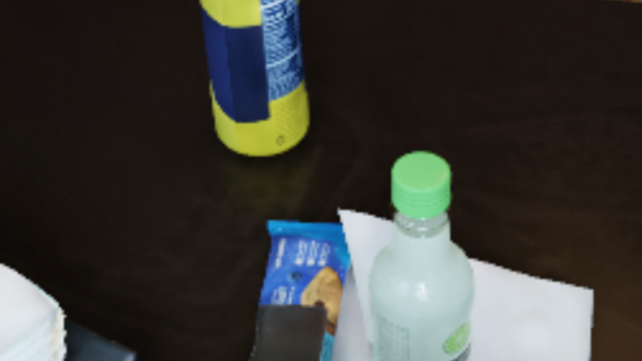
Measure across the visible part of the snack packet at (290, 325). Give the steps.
Actual size ≈ 4.2 cm
Edges: (258, 319), (334, 335)
Size in the image = sqrt((334 - 258)^2 + (335 - 319)^2) = 78 px
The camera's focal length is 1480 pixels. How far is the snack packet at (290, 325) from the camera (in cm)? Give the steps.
Distance from the camera = focal length * actual size / size in the image = 1480 * 4.2 / 78 = 79.7 cm
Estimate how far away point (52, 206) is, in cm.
88.4
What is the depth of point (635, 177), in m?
0.857
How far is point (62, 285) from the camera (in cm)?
83.4
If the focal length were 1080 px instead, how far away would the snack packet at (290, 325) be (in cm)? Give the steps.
Distance from the camera = focal length * actual size / size in the image = 1080 * 4.2 / 78 = 58.2 cm
